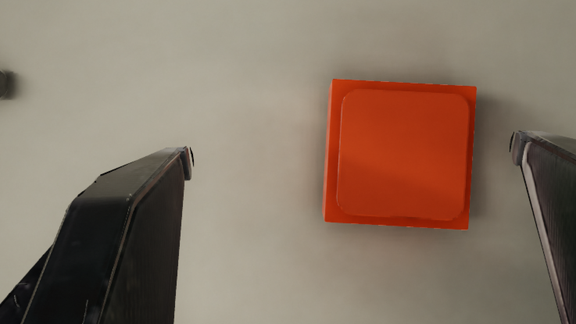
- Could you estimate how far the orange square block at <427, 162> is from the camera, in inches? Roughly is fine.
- 6 in.
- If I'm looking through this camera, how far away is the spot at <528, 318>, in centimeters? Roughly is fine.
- Roughly 17 cm from the viewpoint.
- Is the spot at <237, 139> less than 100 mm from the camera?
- No.
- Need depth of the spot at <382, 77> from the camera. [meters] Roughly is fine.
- I'd estimate 0.17 m.
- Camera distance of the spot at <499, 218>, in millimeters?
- Maybe 166 mm.
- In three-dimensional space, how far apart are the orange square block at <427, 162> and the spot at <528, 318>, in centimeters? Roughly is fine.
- Roughly 6 cm.
